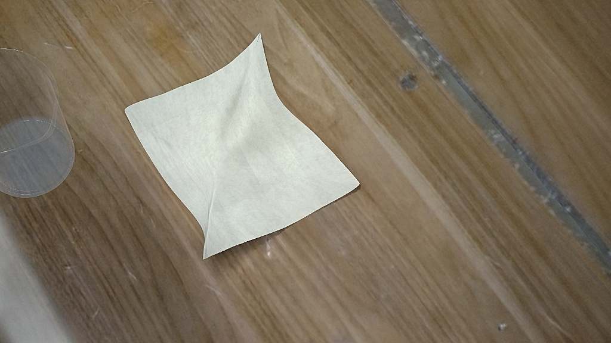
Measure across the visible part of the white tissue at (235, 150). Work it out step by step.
True span ≈ 11.4 cm
Edge pixels: (170, 187), (296, 117)
Apparent span = √((296 − 170)² + (187 − 117)²) = 144 px
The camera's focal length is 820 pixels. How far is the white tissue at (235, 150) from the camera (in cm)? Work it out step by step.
Depth = focal length × true span ÷ apparent span = 820 × 11.4 ÷ 144 = 64.9 cm
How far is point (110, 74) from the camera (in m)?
0.658
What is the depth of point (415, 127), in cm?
66.2
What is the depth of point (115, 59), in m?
0.664
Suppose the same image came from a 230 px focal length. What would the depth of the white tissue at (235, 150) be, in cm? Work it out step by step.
Depth = focal length × true span ÷ apparent span = 230 × 11.4 ÷ 144 = 18.2 cm
